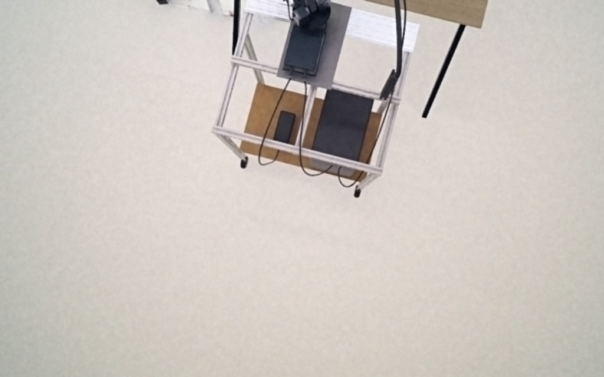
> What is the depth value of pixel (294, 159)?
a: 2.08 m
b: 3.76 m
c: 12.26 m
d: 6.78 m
a
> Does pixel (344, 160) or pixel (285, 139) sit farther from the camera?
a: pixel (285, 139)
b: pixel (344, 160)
a
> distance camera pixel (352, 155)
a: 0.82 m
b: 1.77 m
b
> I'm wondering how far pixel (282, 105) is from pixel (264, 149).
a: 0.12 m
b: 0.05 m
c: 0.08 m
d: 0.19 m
d
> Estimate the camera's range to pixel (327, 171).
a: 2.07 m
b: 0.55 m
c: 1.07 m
a
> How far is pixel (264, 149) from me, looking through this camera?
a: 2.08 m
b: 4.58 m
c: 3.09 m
a
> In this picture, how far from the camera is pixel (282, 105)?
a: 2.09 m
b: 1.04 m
a
